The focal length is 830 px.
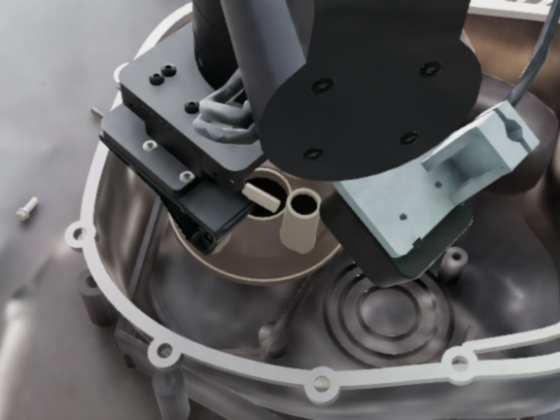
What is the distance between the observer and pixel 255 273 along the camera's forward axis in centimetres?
39.4

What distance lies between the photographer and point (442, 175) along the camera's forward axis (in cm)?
29.8

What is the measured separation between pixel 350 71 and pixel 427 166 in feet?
0.376

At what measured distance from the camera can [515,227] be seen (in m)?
0.467

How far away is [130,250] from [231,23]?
238 mm

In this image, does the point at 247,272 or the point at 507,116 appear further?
the point at 247,272

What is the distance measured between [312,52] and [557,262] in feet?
1.033

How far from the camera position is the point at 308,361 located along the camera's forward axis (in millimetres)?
417

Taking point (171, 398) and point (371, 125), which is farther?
point (171, 398)

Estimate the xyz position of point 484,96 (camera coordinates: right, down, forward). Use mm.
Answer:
(106, -59, 431)

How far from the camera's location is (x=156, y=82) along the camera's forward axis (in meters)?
0.309

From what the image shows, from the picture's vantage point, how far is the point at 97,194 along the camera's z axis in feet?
1.298

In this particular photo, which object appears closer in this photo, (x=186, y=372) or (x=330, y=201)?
(x=330, y=201)

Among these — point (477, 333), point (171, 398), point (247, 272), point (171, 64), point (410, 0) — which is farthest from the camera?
point (477, 333)

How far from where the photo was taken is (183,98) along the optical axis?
1.007 ft

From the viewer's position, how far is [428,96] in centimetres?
20.3

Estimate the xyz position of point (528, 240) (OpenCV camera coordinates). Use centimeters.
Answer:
(13.8, 1.7, 46.3)

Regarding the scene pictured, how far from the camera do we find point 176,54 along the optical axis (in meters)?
0.318

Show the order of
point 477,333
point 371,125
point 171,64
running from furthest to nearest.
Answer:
point 477,333
point 171,64
point 371,125

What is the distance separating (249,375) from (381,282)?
0.073m

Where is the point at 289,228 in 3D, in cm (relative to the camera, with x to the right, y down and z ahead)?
(0.4, 0.9, 38.6)

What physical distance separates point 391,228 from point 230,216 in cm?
6.2

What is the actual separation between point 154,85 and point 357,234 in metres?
0.094
